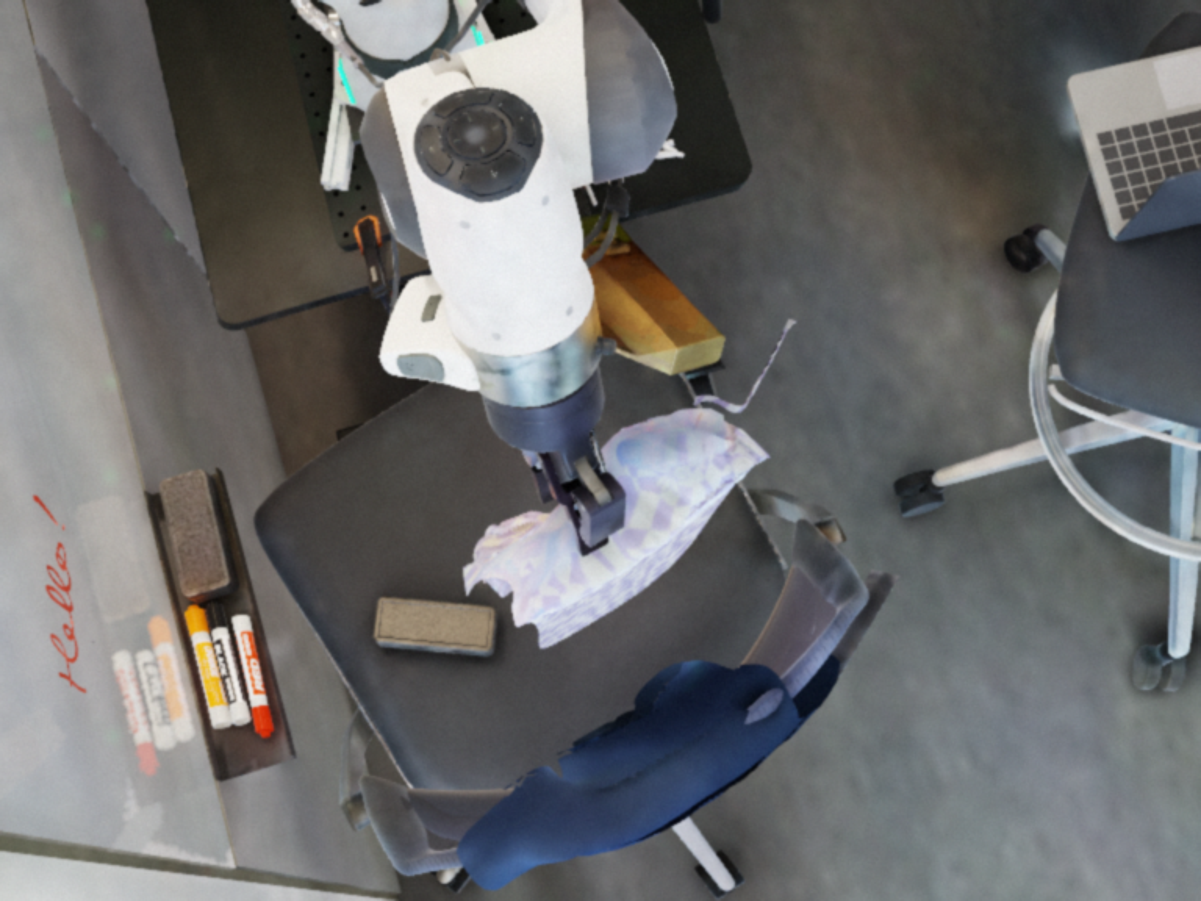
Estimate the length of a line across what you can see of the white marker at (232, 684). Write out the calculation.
Real size ≈ 9.8 cm
Endpoints: (219, 627), (242, 723)
Apparent size = √((242 - 219)² + (723 - 627)²) = 99 px
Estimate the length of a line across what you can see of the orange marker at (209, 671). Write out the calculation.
Real size ≈ 9.8 cm
Endpoints: (199, 631), (223, 728)
Apparent size = √((223 - 199)² + (728 - 631)²) = 100 px
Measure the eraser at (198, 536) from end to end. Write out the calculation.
Real size ≈ 13.0 cm
Endpoints: (184, 473), (213, 598)
Apparent size = √((213 - 184)² + (598 - 473)²) = 128 px
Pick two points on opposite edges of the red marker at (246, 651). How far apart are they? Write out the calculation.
Real size ≈ 9.2 cm
Endpoints: (239, 614), (258, 705)
Apparent size = √((258 - 239)² + (705 - 614)²) = 93 px
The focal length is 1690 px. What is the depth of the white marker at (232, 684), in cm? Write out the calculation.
Distance from the camera = focal length · real size / apparent size = 1690 · 9.8 / 99 = 167.3 cm
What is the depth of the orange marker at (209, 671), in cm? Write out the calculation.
Distance from the camera = focal length · real size / apparent size = 1690 · 9.8 / 100 = 165.6 cm
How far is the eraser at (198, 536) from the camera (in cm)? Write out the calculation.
Distance from the camera = focal length · real size / apparent size = 1690 · 13.0 / 128 = 171.6 cm
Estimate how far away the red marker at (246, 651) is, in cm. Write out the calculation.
Distance from the camera = focal length · real size / apparent size = 1690 · 9.2 / 93 = 167.2 cm
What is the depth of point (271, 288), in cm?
184.0
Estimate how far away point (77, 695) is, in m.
1.308
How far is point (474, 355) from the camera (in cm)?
97.3
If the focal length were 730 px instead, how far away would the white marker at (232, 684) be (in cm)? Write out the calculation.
Distance from the camera = focal length · real size / apparent size = 730 · 9.8 / 99 = 72.3 cm
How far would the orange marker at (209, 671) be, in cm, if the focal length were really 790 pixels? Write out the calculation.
Distance from the camera = focal length · real size / apparent size = 790 · 9.8 / 100 = 77.4 cm
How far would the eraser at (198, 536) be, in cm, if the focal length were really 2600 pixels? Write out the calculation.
Distance from the camera = focal length · real size / apparent size = 2600 · 13.0 / 128 = 264.1 cm
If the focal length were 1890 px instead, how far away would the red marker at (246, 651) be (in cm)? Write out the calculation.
Distance from the camera = focal length · real size / apparent size = 1890 · 9.2 / 93 = 187.0 cm
